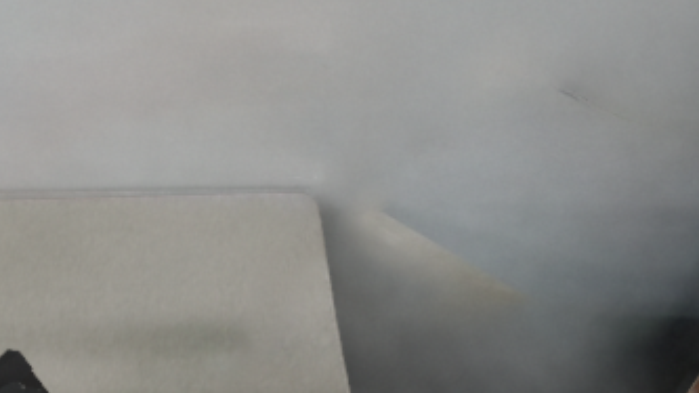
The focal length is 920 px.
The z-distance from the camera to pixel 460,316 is 1.7 m.
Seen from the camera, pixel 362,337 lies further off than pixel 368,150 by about 0.4 m.
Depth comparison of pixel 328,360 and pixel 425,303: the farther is pixel 425,303.
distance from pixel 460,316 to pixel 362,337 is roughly 0.2 m
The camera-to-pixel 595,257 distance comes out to 1.7 m.
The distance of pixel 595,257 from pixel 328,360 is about 0.6 m.
